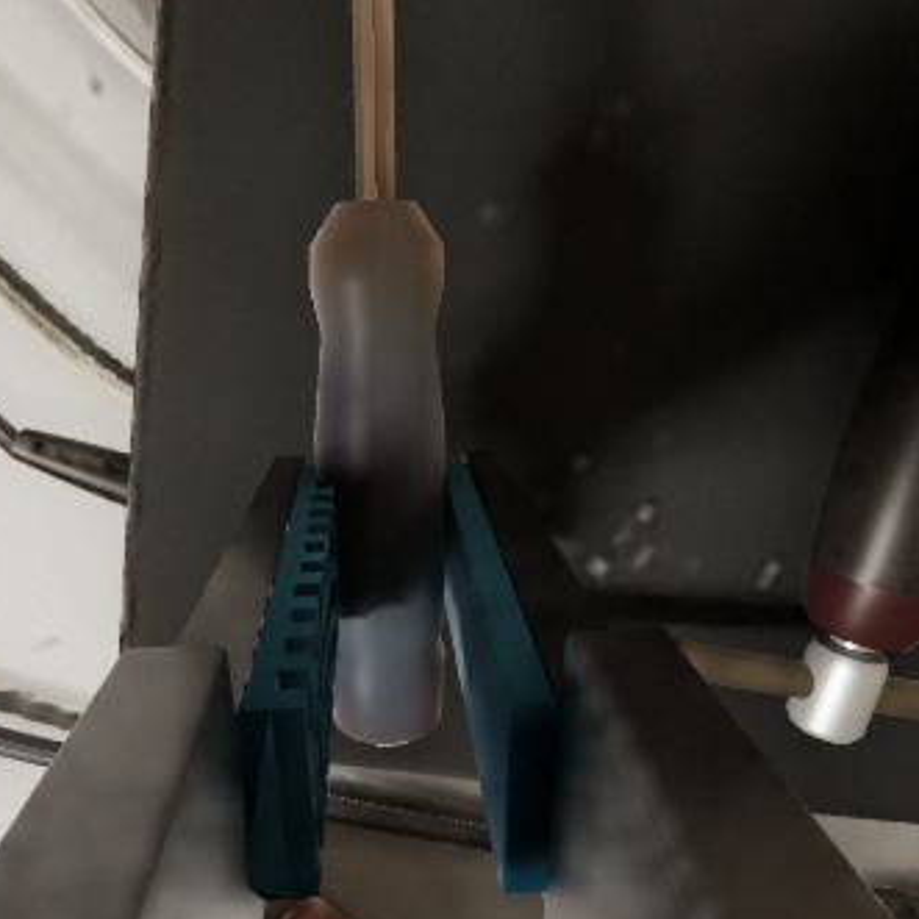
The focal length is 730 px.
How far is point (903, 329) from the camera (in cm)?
10.1
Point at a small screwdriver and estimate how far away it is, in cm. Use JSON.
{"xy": [398, 678], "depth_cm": 8.6}
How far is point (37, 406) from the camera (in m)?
0.163
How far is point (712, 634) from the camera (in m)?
0.129
